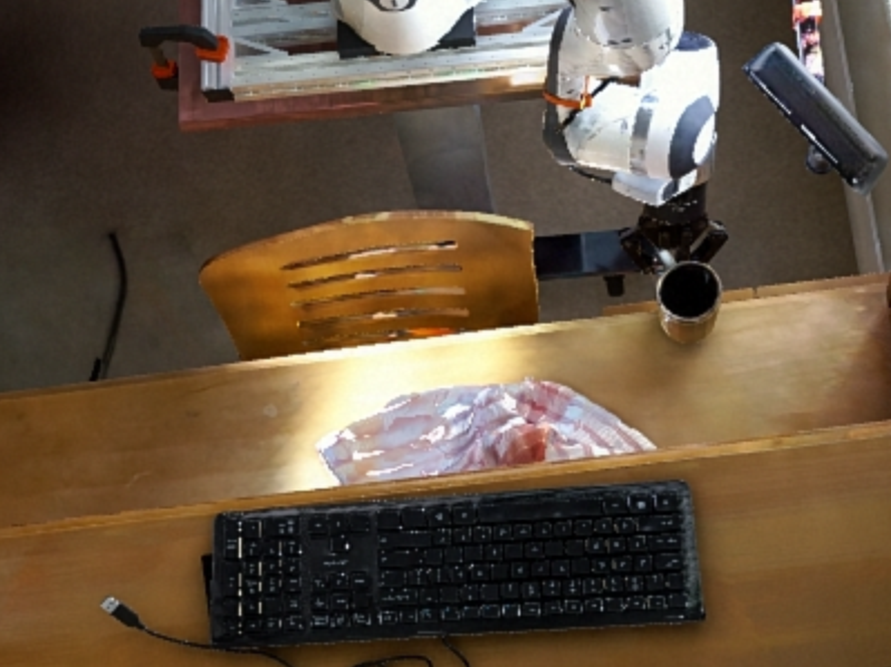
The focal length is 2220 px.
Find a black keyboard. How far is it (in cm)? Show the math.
Position in the image: (559, 578)
Endpoints: (203, 581), (696, 550)
Size in pixels = sqrt((696 - 203)^2 + (581 - 550)^2) = 494 px
Physical size: about 45.3 cm
Distance = focal length * physical size / size in pixels = 2220 * 45.3 / 494 = 203.6 cm
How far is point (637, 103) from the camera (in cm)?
244.9
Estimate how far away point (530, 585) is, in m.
2.02
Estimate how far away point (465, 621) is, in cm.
201.3
